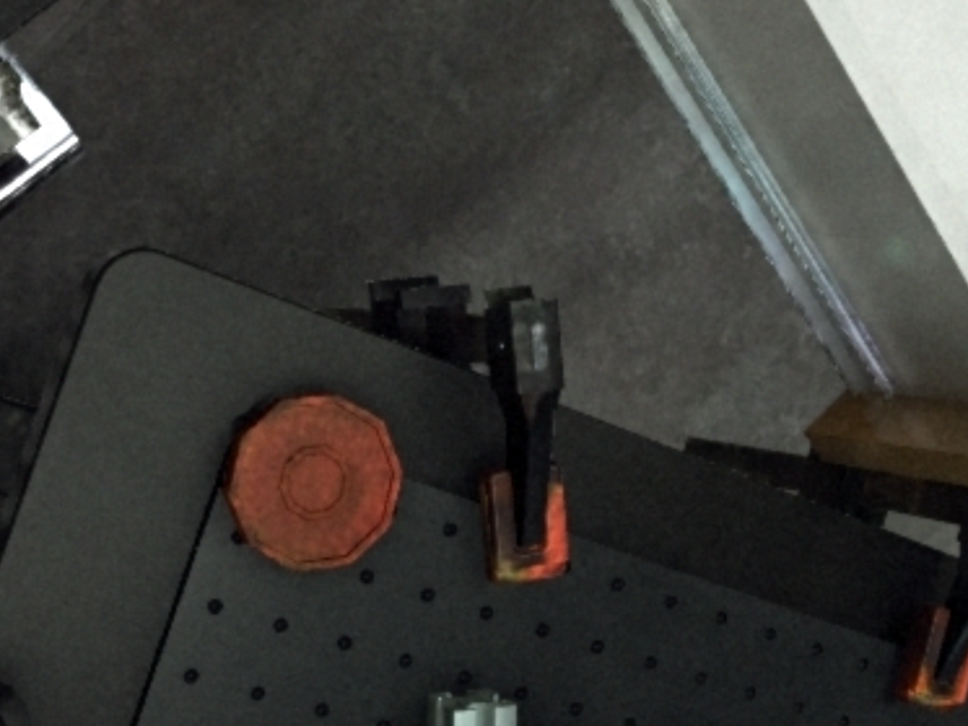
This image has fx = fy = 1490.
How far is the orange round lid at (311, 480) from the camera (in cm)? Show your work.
Actual size ≈ 6.5 cm
Edges: (236, 435), (388, 527)
Size in pixels = √((388 - 236)² + (527 - 435)²) = 178 px
Depth = focal length · actual size / size in pixels = 1490 · 6.5 / 178 = 54.4 cm
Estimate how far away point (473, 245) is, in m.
1.36
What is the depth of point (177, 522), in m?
0.52
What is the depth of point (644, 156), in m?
1.42
